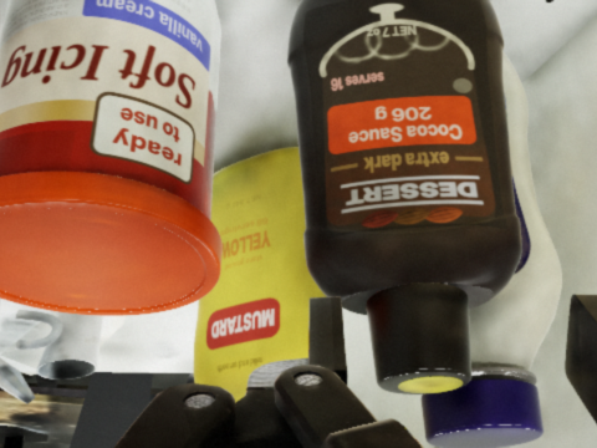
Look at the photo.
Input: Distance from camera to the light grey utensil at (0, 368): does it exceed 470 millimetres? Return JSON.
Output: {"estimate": true}
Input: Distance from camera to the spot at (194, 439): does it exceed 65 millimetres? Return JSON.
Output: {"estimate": true}
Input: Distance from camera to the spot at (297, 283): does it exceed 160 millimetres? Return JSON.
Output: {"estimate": true}
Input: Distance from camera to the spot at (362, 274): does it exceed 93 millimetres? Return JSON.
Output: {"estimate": true}
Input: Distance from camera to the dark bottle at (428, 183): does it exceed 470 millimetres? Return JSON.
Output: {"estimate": false}
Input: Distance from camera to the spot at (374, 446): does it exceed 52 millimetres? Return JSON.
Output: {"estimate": true}
